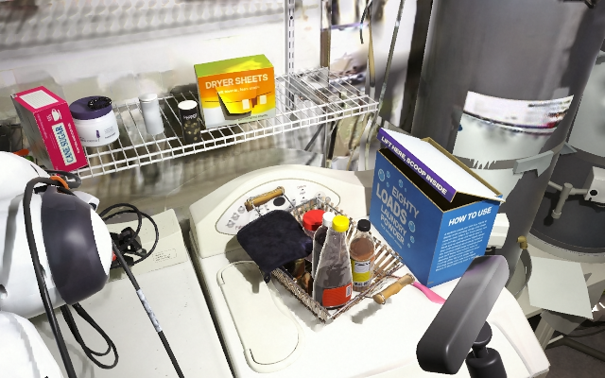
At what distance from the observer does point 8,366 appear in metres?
0.36

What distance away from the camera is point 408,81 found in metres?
1.75

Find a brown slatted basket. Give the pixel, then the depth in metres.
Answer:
(378, 299), 0.954 metres

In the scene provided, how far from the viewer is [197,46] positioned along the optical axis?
4.361 feet

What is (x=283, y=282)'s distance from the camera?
1.16 metres

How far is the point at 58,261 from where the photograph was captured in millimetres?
413

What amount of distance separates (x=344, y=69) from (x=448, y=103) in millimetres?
362

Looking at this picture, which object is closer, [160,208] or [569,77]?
[569,77]

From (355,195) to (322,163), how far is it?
43.3 centimetres

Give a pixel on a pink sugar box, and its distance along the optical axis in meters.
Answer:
(50,140), 0.952 meters

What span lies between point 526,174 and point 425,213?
54.4 cm

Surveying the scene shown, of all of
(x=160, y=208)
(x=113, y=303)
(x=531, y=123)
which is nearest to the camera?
(x=113, y=303)

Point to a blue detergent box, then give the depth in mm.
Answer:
(421, 203), 1100 mm

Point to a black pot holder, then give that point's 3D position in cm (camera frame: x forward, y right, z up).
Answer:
(272, 244), at (113.3, -7.0, -13.1)

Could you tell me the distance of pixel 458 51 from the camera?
4.345 feet

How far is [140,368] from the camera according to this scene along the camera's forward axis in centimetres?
98.8

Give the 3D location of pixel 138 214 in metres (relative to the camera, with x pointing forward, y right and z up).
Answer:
(0.902, -0.308, -0.047)

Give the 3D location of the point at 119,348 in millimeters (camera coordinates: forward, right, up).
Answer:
(1026, -391, -340)

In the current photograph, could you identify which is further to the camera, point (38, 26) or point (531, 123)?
point (531, 123)

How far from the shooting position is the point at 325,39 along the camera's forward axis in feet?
4.85

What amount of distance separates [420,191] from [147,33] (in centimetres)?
80.3
